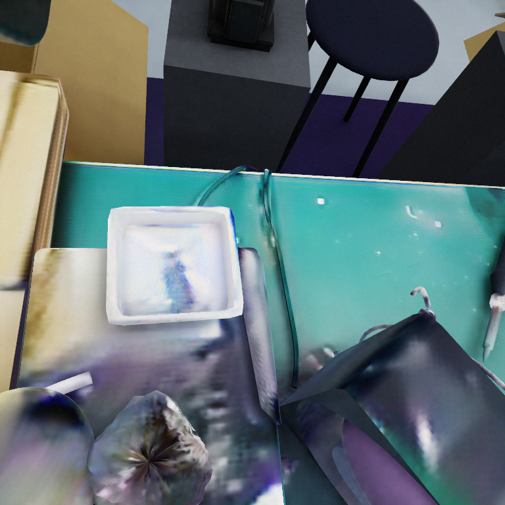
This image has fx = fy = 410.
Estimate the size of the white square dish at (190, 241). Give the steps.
Real size ~ 6.1 cm
Edges: (107, 266), (239, 264)
Size in the image = sqrt((239 - 107)**2 + (266 - 264)**2) = 132 px
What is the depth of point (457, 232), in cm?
36.1
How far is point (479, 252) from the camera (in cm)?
35.7
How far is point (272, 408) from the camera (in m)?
0.185
